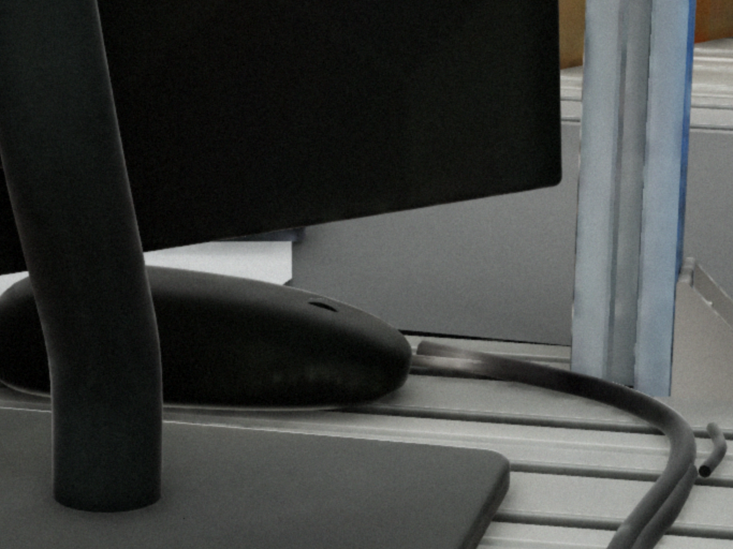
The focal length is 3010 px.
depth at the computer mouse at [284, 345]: 0.856 meters
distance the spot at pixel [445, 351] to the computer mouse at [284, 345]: 0.066 meters
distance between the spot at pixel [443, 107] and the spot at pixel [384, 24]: 0.032 meters
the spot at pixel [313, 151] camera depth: 0.776 meters
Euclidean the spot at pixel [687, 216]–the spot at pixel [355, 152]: 0.329 meters
